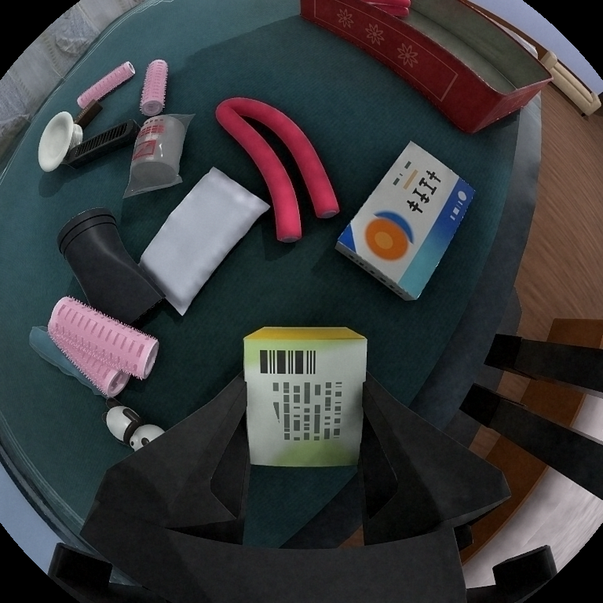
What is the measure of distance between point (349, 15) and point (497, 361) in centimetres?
48.9

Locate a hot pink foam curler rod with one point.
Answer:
[286,233]

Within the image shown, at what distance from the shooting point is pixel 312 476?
0.15 m

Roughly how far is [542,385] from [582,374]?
1.04m

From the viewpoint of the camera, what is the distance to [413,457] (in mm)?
45

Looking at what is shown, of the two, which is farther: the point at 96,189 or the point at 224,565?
the point at 96,189

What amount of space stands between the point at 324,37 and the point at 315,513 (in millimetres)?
437

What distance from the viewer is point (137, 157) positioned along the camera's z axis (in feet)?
0.41

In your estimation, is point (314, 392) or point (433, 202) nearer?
point (314, 392)

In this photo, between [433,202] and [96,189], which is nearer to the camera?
[433,202]

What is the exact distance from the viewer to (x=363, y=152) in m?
0.16

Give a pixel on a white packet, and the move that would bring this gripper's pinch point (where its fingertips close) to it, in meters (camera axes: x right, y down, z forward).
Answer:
(186, 238), offset (-0.072, -0.071, 0.036)

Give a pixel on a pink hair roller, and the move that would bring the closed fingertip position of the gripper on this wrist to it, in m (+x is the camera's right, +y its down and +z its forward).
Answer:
(130, 347), offset (-0.103, -0.004, 0.021)

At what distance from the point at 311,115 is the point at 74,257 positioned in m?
0.20

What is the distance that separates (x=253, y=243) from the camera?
0.16m

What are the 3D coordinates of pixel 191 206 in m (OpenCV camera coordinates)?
(-0.070, -0.060, 0.146)

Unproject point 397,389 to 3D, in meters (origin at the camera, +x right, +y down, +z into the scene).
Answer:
(0.063, 0.057, 0.154)

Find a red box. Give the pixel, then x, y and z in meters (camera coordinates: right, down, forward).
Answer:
[449,63], at (0.111, -0.178, 0.110)

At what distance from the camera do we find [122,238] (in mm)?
163

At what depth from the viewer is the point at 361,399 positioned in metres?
0.09

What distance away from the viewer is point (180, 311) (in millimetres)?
150

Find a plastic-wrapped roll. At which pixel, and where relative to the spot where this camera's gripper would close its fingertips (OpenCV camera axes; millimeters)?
[155,174], offset (-98, -115, 28)

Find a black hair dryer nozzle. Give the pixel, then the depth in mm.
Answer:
[130,288], 142 mm
